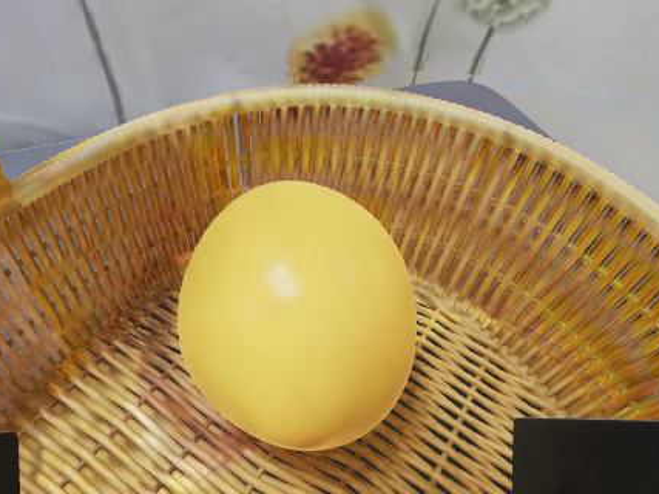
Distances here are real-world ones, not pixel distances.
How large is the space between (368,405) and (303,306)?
3.4cm

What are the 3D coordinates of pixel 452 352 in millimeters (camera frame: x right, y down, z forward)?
(50, 43, 203)

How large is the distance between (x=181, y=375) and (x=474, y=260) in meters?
0.13

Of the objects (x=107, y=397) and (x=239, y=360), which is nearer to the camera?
(x=239, y=360)

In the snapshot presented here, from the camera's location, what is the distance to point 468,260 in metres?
0.20

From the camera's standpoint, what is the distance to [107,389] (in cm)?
17.8

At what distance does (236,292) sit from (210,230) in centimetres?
3.1

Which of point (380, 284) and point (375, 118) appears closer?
point (380, 284)

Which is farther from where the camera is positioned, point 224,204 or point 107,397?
point 224,204

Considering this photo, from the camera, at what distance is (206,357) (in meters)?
0.13

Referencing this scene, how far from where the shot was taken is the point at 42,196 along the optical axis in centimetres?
14.3

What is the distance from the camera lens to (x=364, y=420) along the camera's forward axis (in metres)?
0.14

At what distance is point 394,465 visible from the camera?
170 mm

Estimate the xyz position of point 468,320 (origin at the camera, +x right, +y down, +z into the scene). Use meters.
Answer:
(0.059, 0.031, 0.212)

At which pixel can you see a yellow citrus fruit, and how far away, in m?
(250, 301), 0.124 m

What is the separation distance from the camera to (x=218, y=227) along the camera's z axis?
0.476 ft

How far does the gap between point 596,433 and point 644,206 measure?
0.374 ft

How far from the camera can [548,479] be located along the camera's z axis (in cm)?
7.6
